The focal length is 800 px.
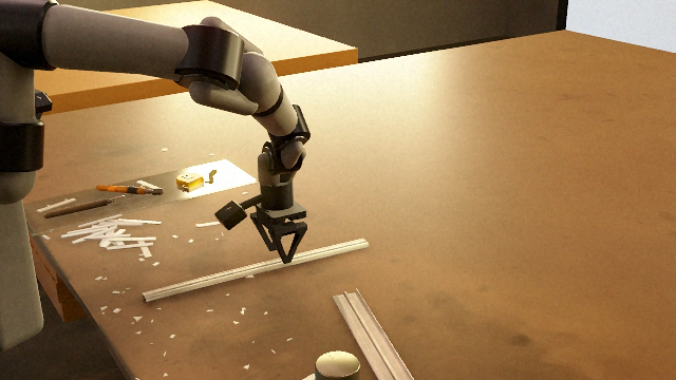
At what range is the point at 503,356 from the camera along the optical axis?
46.09 inches

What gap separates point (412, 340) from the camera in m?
1.212

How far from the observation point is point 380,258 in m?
1.463

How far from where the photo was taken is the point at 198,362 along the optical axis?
3.822 feet

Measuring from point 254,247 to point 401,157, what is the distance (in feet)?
1.883

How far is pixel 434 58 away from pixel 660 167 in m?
1.193

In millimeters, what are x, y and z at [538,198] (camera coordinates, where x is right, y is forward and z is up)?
(427, 1706, -19)

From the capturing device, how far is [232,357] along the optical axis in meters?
1.176

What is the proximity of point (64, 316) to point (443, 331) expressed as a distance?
1.858m

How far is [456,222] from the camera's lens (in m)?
1.603

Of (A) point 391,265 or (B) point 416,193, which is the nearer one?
(A) point 391,265

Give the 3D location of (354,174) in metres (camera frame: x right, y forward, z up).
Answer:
(0.038, 1.850, 0.035)

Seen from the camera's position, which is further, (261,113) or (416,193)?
(416,193)

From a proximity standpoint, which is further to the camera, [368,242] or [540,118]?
[540,118]

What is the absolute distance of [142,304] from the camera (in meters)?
1.320

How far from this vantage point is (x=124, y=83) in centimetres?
255.7

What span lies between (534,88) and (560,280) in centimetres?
126.3
